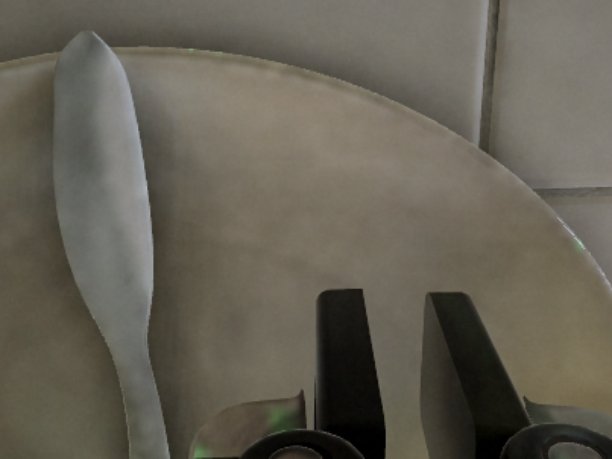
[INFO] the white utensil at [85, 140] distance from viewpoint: 11.9 cm
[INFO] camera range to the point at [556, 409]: 6.8 cm
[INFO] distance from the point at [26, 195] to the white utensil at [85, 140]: 2.9 cm
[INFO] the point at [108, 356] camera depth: 16.5 cm
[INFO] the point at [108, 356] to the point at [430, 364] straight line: 10.1 cm
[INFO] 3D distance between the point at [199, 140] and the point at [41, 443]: 10.1 cm
